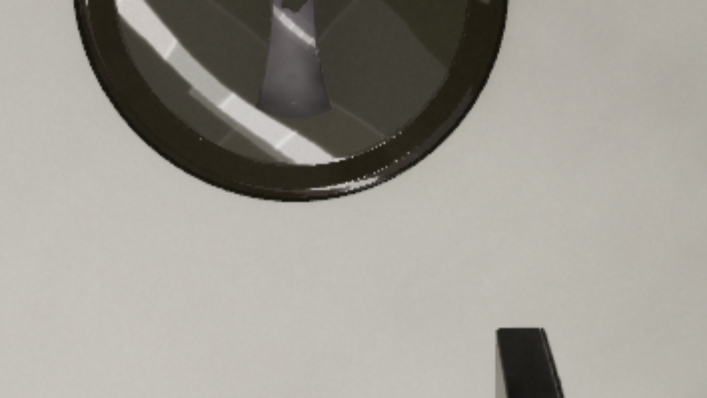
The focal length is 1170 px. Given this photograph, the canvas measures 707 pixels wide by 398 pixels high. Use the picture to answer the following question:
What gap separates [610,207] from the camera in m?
0.32

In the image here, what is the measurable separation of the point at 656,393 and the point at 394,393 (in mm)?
77

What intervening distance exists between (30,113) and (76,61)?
19 millimetres

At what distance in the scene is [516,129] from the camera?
1.042 feet

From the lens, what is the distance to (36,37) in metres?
0.31

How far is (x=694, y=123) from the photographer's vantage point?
1.047 feet

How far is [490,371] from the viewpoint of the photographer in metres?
0.33

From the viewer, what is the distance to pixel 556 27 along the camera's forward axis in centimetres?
31.2

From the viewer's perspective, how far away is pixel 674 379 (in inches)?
13.26

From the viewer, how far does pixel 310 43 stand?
289mm

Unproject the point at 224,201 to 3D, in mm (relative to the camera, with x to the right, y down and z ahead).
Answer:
(-35, 1, 319)

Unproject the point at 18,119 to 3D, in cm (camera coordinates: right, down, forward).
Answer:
(-8.7, -2.1, 31.2)

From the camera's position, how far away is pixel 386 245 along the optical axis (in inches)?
12.75

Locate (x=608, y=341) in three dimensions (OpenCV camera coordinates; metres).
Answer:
(0.074, 0.041, 0.333)

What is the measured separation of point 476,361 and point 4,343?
0.13m

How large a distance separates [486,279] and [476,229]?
15 mm
